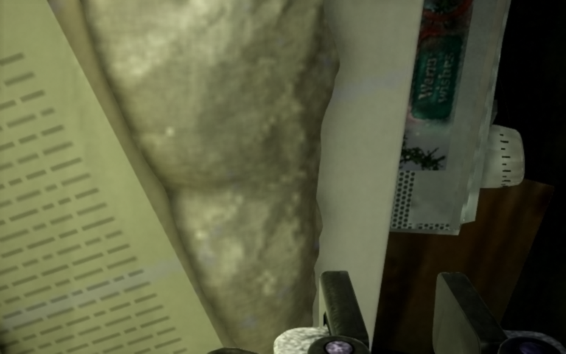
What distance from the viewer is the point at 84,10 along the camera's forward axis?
0.181 m

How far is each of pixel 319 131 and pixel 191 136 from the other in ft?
0.199

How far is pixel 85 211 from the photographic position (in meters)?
0.187

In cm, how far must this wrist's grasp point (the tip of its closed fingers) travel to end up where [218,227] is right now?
6.6

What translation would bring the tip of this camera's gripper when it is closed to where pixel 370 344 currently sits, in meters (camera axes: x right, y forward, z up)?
(0.017, 0.171, -0.053)

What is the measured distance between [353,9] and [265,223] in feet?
0.287

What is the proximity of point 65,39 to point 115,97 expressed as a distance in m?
0.028

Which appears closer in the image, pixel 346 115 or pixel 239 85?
pixel 239 85

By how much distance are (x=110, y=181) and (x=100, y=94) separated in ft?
0.079

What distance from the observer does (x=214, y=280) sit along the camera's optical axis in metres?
0.220

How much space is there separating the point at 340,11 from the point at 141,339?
0.136 meters

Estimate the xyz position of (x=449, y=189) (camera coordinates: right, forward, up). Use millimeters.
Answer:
(134, 536, -10)

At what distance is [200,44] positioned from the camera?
0.562 feet

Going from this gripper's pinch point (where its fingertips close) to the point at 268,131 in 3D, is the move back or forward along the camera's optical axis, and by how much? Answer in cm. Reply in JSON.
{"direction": "forward", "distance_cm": 2.6}

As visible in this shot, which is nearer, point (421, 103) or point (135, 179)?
point (135, 179)

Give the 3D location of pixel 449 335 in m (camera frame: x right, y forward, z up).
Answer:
(0.040, 0.158, -0.038)

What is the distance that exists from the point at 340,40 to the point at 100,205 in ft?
0.375

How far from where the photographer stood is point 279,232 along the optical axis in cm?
22.6

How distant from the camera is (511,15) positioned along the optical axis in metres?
1.024

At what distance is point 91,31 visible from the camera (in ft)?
0.593

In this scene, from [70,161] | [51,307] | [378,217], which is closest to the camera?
[70,161]

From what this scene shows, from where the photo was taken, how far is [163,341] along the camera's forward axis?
0.218 metres

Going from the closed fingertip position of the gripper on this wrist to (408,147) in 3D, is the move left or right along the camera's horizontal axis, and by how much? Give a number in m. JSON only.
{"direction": "right", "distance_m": 0.069}

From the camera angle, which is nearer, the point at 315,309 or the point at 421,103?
the point at 315,309

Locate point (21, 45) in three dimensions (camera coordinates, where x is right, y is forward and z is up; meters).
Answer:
(-0.063, 0.160, 0.032)

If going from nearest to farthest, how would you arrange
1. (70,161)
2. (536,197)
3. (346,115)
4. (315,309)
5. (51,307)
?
(70,161), (51,307), (346,115), (315,309), (536,197)

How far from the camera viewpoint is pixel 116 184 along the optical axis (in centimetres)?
18.5
